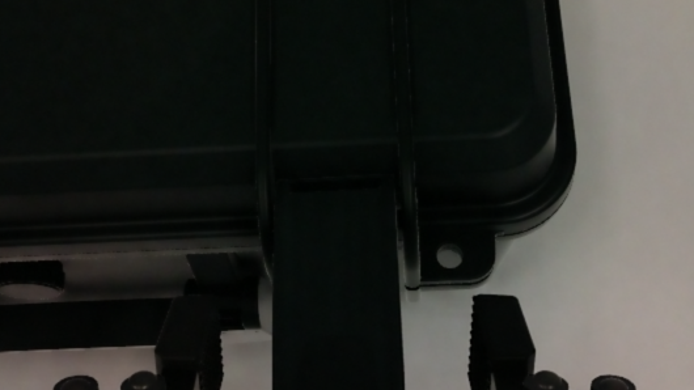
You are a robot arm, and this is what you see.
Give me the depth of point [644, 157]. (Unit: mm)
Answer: about 330 mm
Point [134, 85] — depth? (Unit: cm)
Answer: about 20.9 cm
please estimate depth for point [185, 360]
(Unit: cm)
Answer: about 15.9 cm
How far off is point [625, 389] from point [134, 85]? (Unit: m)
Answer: about 0.119 m
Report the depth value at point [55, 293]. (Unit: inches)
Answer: about 10.1 in
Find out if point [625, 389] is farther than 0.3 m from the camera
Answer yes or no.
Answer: no
